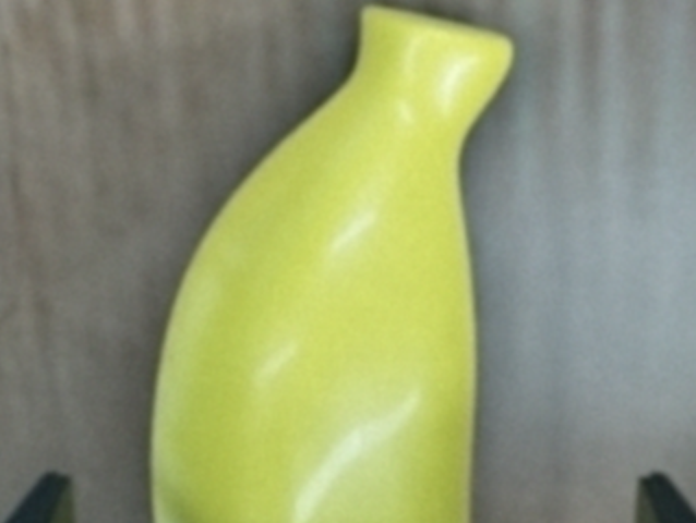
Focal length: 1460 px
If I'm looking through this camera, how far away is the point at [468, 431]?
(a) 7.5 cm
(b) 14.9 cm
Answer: b
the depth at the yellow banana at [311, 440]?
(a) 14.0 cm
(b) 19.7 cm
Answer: a
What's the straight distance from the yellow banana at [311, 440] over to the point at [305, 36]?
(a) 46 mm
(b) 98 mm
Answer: a
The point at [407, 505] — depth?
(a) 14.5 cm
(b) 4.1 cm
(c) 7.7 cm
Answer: a
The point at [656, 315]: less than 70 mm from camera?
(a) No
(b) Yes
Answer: a
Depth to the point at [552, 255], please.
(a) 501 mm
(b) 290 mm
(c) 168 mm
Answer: c
